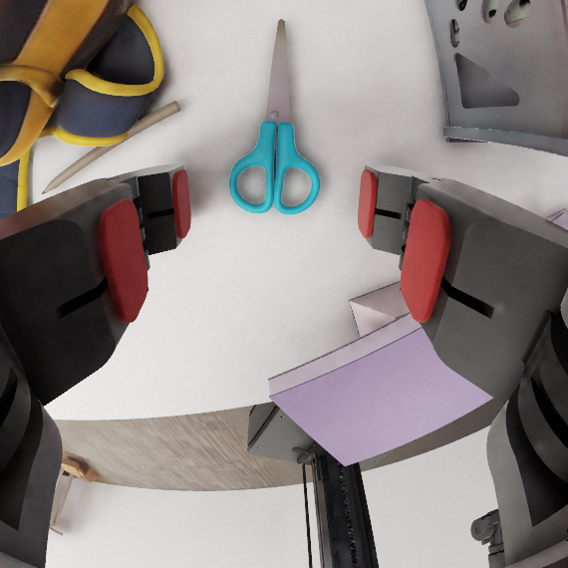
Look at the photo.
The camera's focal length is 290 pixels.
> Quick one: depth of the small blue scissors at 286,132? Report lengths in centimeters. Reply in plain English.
Roughly 14.8 cm.
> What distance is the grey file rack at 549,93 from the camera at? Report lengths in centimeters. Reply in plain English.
Roughly 6.3 cm from the viewpoint.
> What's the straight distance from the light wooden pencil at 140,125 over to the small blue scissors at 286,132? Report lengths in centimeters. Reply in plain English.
Roughly 8.8 cm in a straight line.
